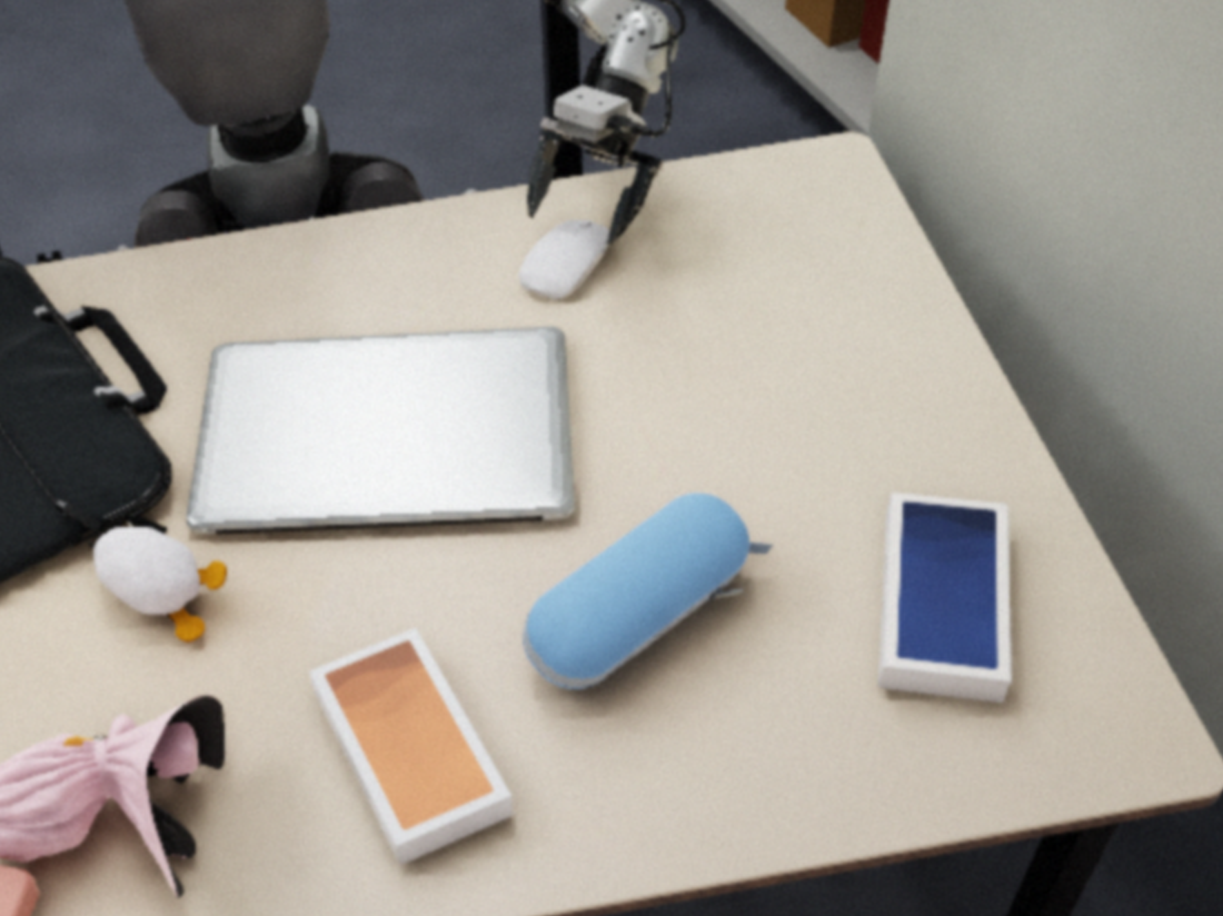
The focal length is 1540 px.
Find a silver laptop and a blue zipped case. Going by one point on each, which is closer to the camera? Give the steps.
Silver laptop: at (339, 441), depth ≈ 131.8 cm
Blue zipped case: at (585, 628), depth ≈ 111.5 cm
Compare the depths: 111.5 < 131.8
Closer: blue zipped case
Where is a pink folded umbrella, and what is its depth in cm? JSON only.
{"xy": [47, 812], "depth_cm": 105.9}
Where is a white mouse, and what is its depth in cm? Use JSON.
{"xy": [559, 267], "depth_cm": 143.0}
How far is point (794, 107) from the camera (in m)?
2.850
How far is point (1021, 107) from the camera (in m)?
1.382
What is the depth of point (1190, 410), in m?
1.336
